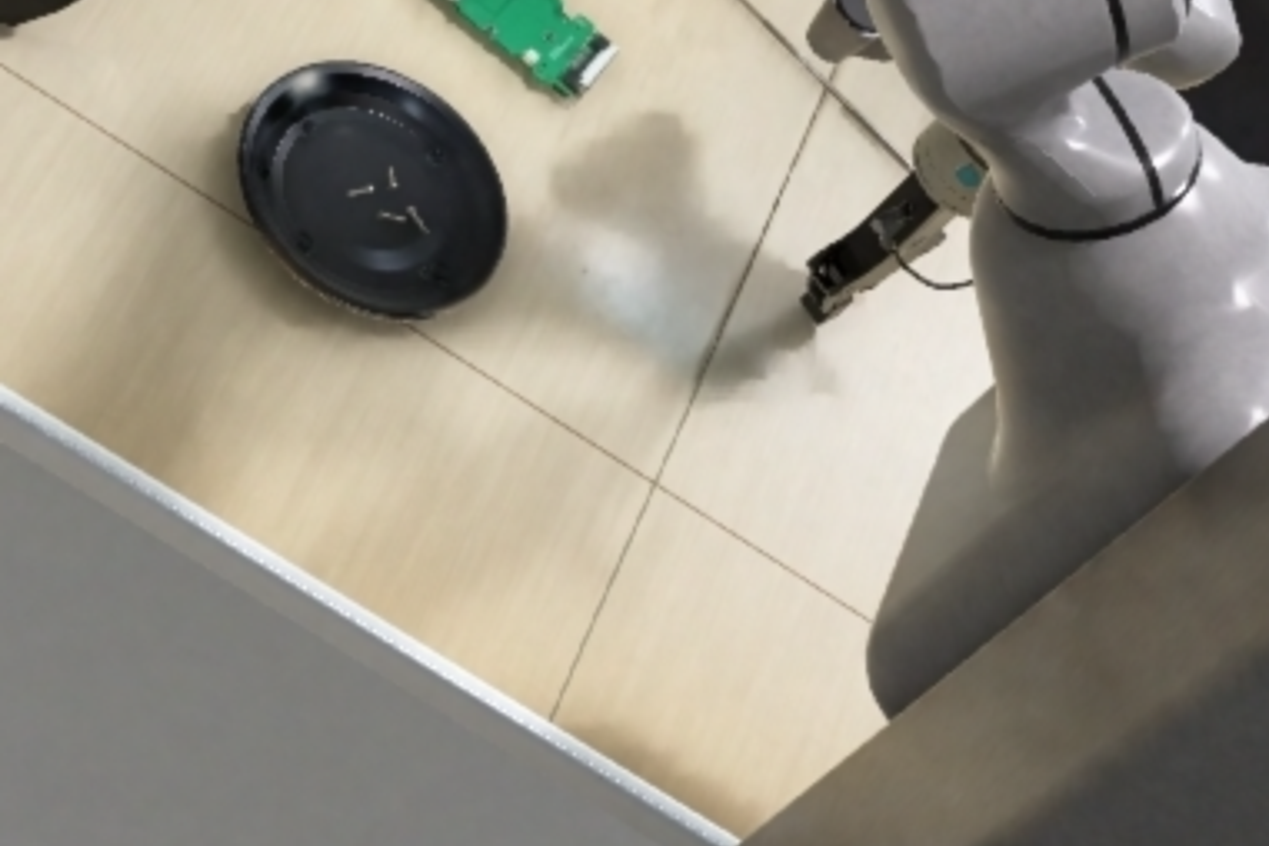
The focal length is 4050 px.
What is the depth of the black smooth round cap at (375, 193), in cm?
203.9
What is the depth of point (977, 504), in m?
1.670
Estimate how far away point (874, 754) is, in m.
1.663
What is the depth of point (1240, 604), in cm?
139.2
